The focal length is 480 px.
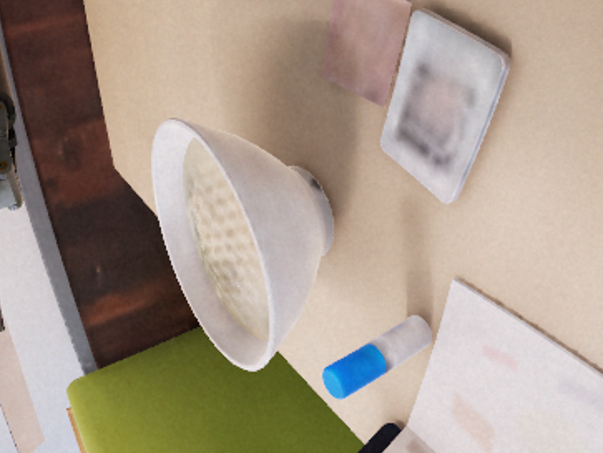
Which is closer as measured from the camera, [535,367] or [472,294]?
[535,367]

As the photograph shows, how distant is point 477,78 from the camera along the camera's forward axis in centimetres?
22.0

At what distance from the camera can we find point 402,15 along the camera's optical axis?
249mm

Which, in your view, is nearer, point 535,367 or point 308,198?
point 535,367

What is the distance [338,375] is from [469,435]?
0.382 ft

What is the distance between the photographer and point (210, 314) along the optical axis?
431 mm

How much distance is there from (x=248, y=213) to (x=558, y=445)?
23.8cm

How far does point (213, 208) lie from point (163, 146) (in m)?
0.071

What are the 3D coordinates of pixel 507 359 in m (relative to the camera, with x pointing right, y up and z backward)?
(0.127, -0.079, -0.264)

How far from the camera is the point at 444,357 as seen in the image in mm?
311

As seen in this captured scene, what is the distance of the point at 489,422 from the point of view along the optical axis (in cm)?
28.7

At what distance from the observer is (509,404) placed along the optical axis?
26.9 centimetres

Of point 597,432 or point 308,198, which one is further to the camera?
point 308,198

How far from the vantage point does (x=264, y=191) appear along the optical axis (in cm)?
29.5

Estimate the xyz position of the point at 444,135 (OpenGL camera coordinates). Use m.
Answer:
(0.080, 0.047, -0.251)

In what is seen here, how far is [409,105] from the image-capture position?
0.263 meters

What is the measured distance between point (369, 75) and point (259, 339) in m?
0.221
